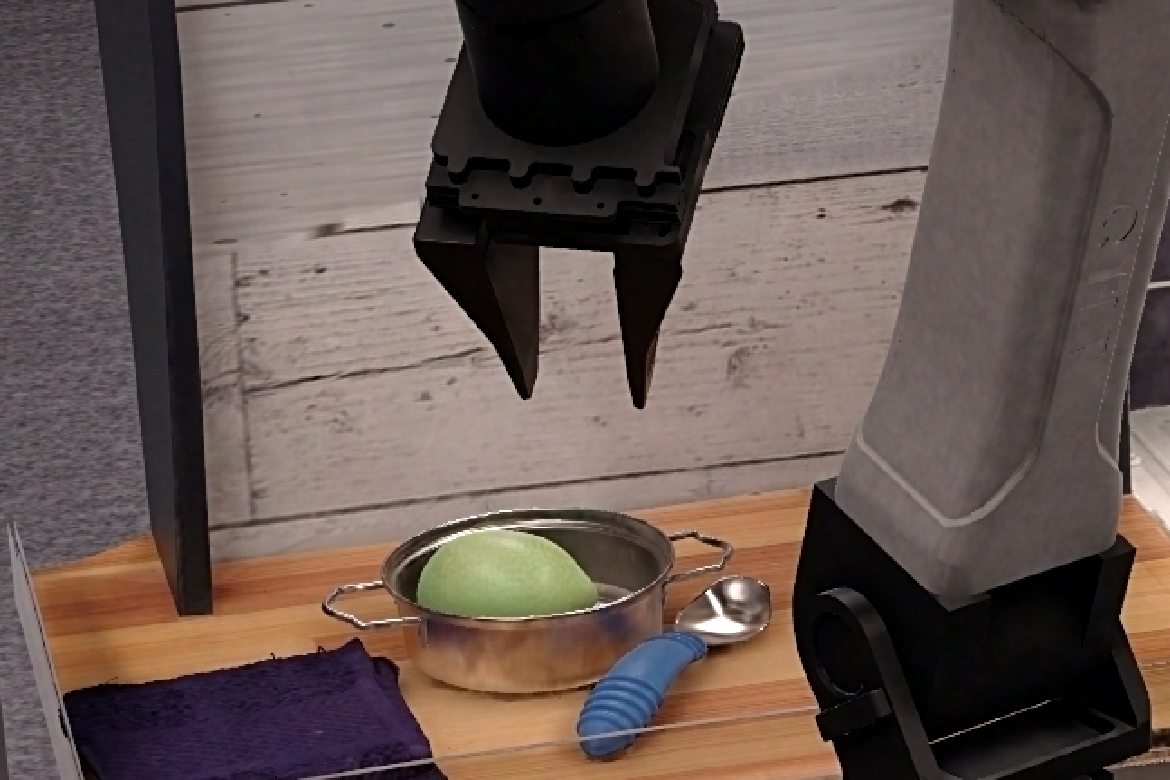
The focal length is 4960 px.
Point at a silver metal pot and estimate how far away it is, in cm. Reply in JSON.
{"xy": [559, 645], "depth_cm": 165.4}
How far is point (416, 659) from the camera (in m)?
1.681
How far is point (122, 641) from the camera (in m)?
1.728
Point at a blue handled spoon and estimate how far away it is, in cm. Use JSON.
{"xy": [615, 710], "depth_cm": 161.5}
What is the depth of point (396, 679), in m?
1.657
